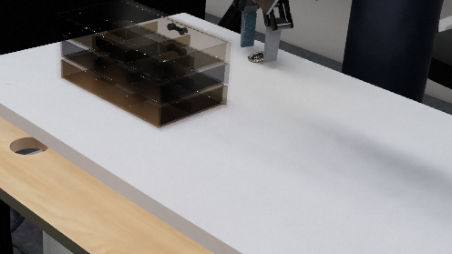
In the real world, the longest dimension of the clear plastic organizer is about 0.271 m.
The estimated depth of the clear plastic organizer from the camera is 0.979 m.
